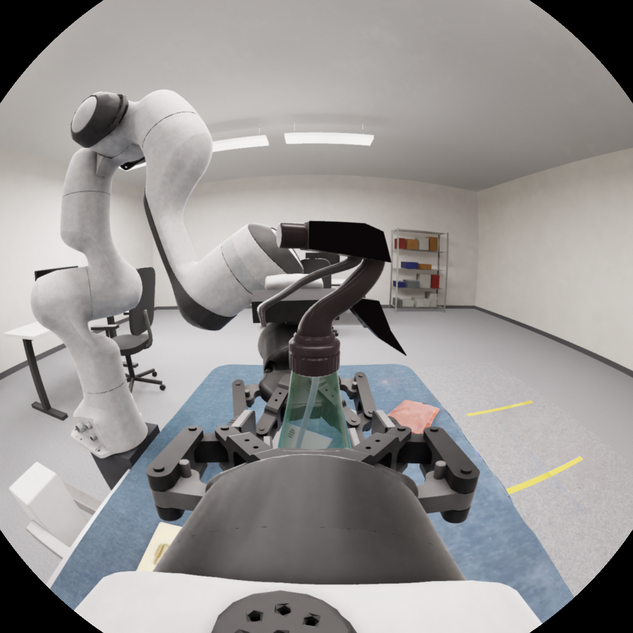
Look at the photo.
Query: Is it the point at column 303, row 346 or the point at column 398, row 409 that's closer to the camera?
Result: The point at column 303, row 346
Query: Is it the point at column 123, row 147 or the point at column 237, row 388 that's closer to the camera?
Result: The point at column 237, row 388
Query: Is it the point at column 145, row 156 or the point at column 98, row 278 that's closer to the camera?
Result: The point at column 145, row 156
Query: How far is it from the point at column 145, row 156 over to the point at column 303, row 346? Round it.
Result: 0.38 m
